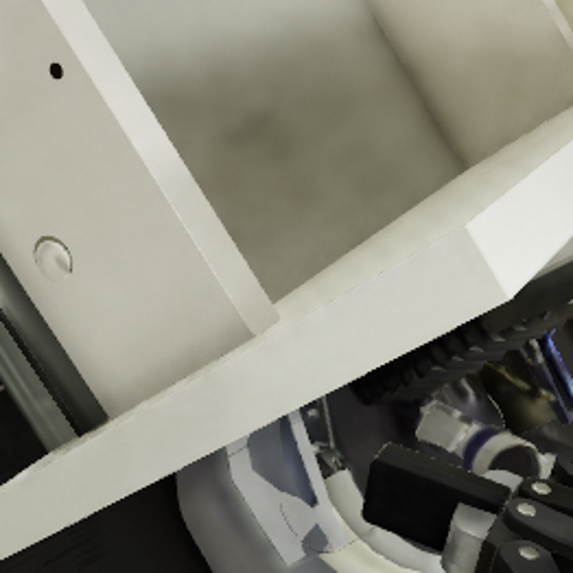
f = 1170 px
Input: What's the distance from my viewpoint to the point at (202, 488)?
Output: 202.6 cm
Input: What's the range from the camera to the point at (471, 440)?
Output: 198.1 cm
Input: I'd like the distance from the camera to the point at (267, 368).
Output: 23.5 cm
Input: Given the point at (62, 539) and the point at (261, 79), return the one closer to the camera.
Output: the point at (261, 79)
